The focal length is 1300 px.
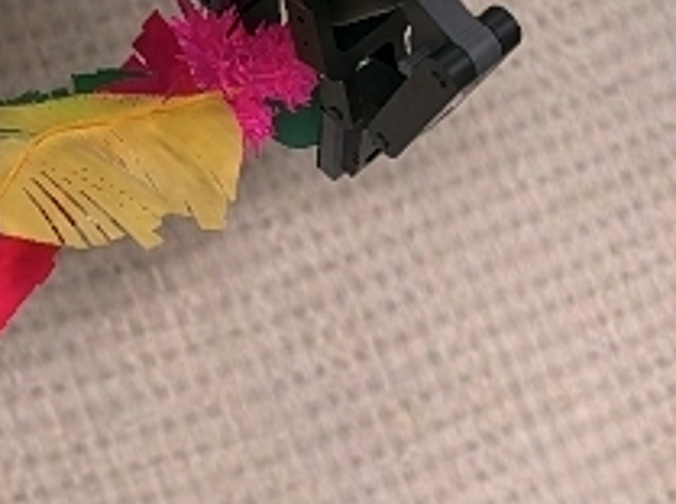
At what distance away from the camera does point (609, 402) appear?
47.6 centimetres

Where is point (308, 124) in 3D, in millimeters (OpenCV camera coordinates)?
(-9, -40, 407)

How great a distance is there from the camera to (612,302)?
0.483 m

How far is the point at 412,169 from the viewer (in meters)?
0.483

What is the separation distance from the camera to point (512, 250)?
482 mm

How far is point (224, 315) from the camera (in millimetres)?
466

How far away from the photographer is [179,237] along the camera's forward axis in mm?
469

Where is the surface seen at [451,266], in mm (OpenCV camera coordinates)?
(42, 5, 478)

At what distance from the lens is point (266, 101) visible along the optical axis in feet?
1.283

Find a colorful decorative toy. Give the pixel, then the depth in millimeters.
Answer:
[153, 101], 352 millimeters

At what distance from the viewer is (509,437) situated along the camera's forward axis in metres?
0.470
